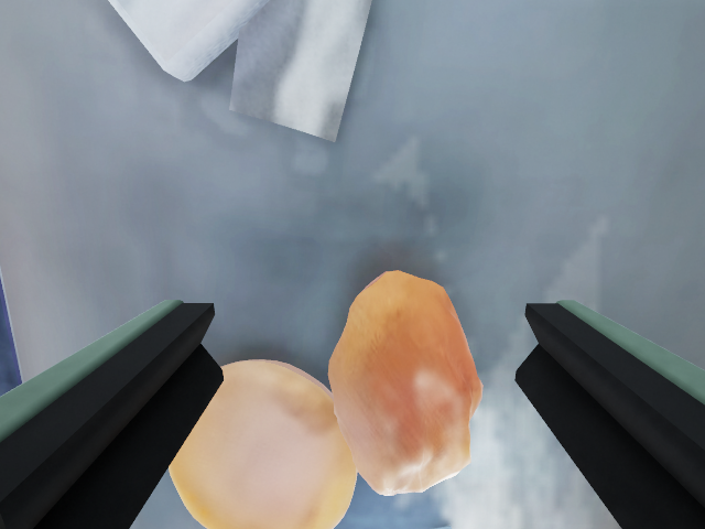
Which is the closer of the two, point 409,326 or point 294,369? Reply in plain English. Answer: When point 409,326 and point 294,369 are compared by distance to the camera, the closer is point 409,326.
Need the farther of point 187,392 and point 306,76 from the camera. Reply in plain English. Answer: Of point 187,392 and point 306,76, the one with the larger depth is point 306,76.
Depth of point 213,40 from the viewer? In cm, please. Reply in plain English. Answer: The depth of point 213,40 is 10.6 centimetres.
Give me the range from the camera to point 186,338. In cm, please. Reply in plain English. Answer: In camera coordinates, point 186,338 has a depth of 6.8 centimetres.
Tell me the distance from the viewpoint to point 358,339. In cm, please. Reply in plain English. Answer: In camera coordinates, point 358,339 has a depth of 11.7 centimetres.
